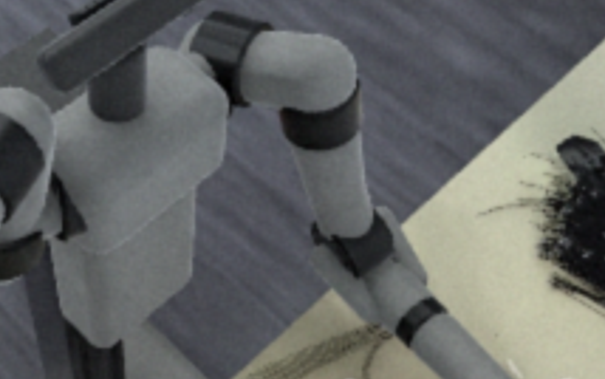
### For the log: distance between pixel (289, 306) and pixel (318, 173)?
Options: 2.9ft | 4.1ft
4.1ft

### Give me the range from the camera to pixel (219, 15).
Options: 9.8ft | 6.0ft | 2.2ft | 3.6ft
3.6ft

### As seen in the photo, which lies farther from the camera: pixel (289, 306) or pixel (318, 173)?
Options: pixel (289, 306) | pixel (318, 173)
pixel (289, 306)

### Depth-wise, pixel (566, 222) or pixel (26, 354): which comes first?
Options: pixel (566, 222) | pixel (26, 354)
pixel (566, 222)

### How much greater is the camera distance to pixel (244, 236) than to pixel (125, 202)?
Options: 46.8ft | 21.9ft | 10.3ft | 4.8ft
4.8ft

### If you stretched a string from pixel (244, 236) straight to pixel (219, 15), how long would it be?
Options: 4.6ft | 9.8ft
4.6ft

